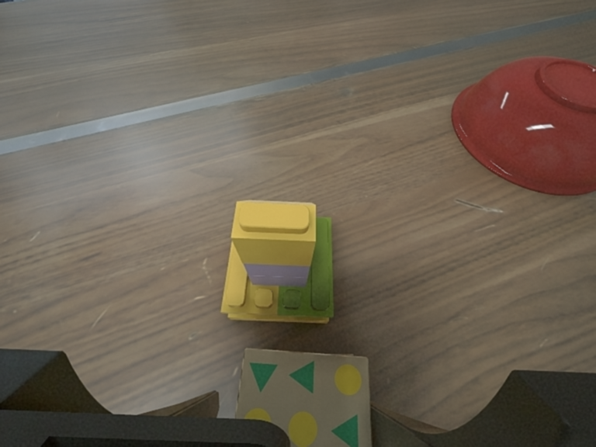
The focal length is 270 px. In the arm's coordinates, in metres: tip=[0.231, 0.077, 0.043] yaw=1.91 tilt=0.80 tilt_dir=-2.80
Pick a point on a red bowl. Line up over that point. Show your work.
Red bowl: at (555, 126)
Going straight down, the gripper lands at: (287, 400)
Error right in the picture: about 0.201 m
Error up in the picture: about 0.190 m
Picture right, in the arm's axes = (cos(yaw), sin(yaw)) = (cos(1.91), sin(1.91)) = (-0.333, 0.943)
Picture up, in the arm's axes = (-sin(yaw), cos(yaw)) = (-0.943, -0.333)
Move = error right * picture right + error up * picture up = 0.201 * (-0.333, 0.943) + 0.190 * (-0.943, -0.333) = (-0.246, 0.126) m
Goal = tip + move = (0.231, 0.077) + (-0.246, 0.126) = (-0.015, 0.203) m
Length of the move = sqrt((-0.246)^2 + 0.126^2) = 0.276 m
Lined up to begin with (within 0.02 m)? 0.276 >= 0.02, so no
